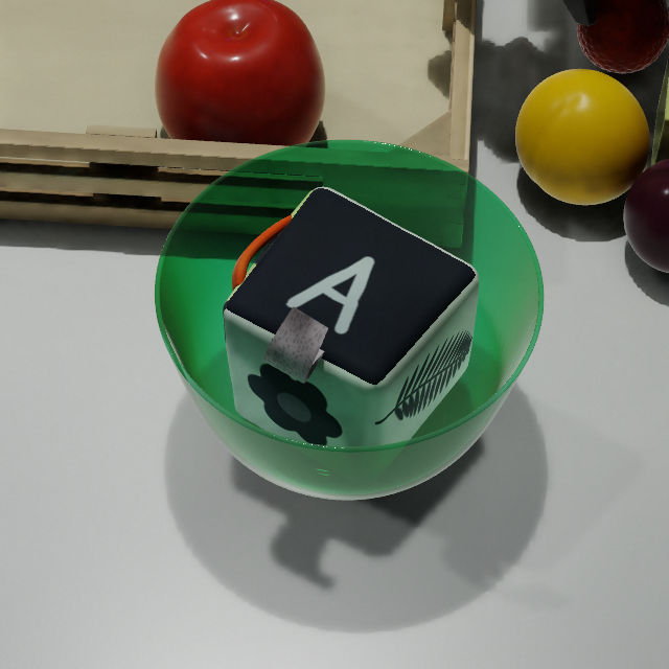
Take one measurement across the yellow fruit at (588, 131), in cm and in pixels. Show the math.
Real size ≈ 5.8 cm
Endpoints: (536, 183), (629, 91)
Size in the image = √((629 - 536)² + (183 - 91)²) = 131 px
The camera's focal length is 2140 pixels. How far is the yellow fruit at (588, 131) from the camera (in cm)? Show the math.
Distance from the camera = focal length · real size / size in the image = 2140 · 5.8 / 131 = 94.7 cm
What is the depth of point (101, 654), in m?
0.84
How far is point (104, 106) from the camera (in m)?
1.00
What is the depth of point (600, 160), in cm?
93.6
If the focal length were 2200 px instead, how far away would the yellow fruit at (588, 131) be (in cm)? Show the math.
Distance from the camera = focal length · real size / size in the image = 2200 · 5.8 / 131 = 97.4 cm
